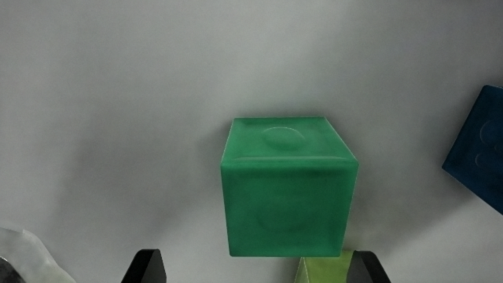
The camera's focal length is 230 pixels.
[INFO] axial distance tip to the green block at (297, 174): 0.6 cm
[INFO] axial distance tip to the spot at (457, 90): 5.7 cm
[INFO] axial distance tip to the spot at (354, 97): 5.8 cm
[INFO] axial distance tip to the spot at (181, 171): 6.1 cm
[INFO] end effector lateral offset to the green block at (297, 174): Right by 1.6 cm
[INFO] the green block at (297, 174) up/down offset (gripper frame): Up by 3.2 cm
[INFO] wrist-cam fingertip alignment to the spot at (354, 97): Right by 5.7 cm, then up by 4.8 cm
